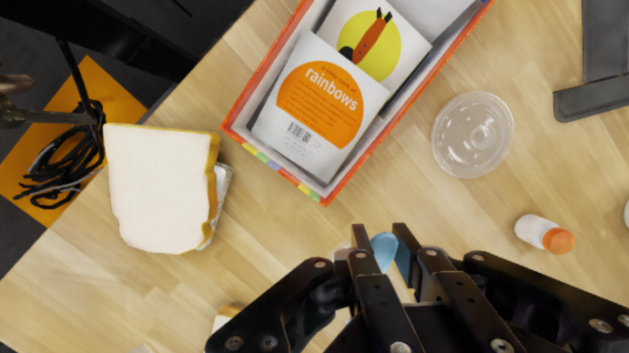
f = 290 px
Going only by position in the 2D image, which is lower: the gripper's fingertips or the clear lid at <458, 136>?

In the 2D image, the gripper's fingertips appear lower than the clear lid at <458, 136>.

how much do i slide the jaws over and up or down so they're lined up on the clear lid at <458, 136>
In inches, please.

Roughly 4.5 inches to the right and 1.7 inches up.

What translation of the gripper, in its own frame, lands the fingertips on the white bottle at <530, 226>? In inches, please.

Using the gripper's own axes, the move from the fingertips to the white bottle at <530, 226> is 8.1 inches to the right, 2.2 inches down and 5.5 inches forward.

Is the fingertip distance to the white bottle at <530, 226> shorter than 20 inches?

yes

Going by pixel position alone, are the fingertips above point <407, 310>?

Yes.

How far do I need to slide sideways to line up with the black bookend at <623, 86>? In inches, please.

Should be 11.9 inches to the right.

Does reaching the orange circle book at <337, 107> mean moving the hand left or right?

Going by the photo, left.

